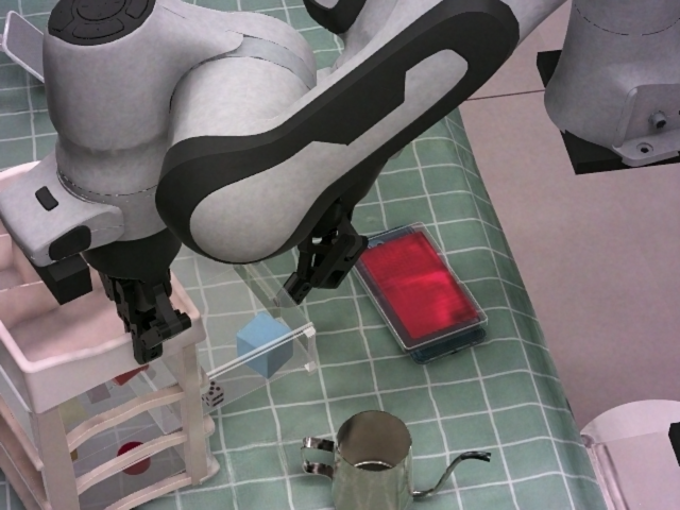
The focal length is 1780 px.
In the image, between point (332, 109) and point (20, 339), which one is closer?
point (332, 109)

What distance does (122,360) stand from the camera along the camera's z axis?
1375mm

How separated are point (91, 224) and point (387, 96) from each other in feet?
0.856

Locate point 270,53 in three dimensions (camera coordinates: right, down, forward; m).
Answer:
(-0.045, -0.130, 1.149)

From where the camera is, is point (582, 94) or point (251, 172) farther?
point (582, 94)

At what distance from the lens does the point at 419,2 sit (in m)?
1.037

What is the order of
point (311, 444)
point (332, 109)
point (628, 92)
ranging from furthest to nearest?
point (628, 92)
point (311, 444)
point (332, 109)

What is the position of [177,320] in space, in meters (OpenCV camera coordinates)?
(-0.117, 0.047, 1.288)

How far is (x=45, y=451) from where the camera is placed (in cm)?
139.3

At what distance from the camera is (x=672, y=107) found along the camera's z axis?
1789 millimetres

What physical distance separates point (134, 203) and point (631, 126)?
2.408 feet

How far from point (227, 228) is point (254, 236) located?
0.018m

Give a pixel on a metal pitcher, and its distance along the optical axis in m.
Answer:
(374, 479), 1.469 m

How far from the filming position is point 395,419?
1.501 metres

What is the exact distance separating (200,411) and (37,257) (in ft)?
1.035

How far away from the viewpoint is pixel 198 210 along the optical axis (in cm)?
109.0

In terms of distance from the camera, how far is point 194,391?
145.3 cm

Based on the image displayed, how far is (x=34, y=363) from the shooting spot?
1326mm
